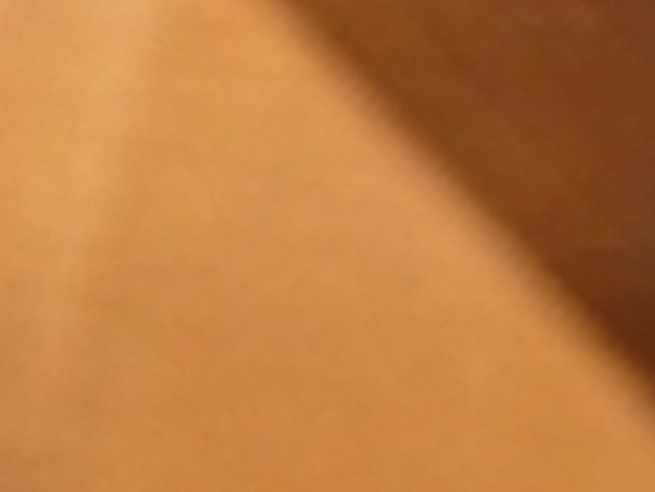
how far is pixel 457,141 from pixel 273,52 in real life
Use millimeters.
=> 18 millimetres
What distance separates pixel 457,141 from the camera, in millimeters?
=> 131 millimetres
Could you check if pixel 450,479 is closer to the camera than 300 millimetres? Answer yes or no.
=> yes
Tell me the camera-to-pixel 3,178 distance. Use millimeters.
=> 133 millimetres
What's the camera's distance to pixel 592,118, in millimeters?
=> 131 millimetres
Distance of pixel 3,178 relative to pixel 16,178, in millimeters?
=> 1 millimetre
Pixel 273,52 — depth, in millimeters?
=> 134 millimetres
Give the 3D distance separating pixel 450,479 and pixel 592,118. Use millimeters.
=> 34 millimetres
